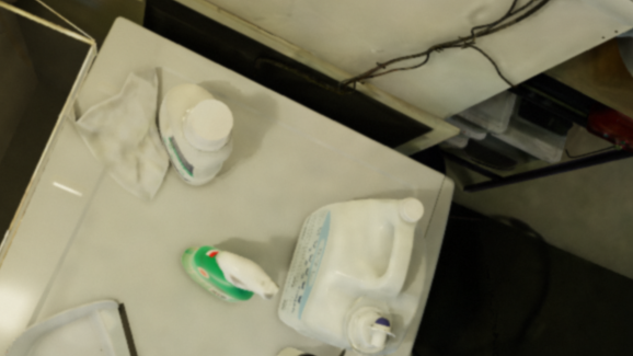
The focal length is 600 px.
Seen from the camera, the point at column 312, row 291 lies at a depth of 86 centimeters.
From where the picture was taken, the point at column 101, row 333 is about 90 centimeters away.
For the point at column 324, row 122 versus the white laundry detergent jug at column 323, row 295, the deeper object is the point at column 324, row 122.
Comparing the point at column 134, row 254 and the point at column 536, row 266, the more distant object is the point at column 536, row 266.
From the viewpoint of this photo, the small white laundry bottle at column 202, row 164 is 85 centimeters away.
